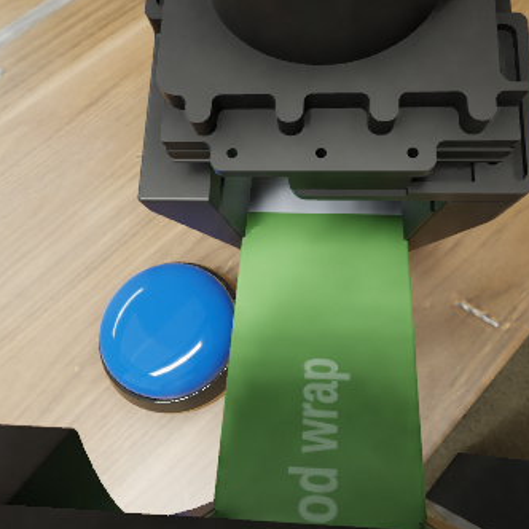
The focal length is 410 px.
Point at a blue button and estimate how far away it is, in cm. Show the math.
Location: (152, 329)
Opposite edges: (156, 412), (173, 262)
Apparent size = sqrt((173 - 156)^2 + (412 - 262)^2) = 151 px
True size: about 8.1 cm
Depth = focal length * true size / apparent size = 410 * 8.1 / 151 = 22.0 cm
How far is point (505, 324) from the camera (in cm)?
24.3
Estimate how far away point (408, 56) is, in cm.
8.7
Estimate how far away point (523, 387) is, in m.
1.076
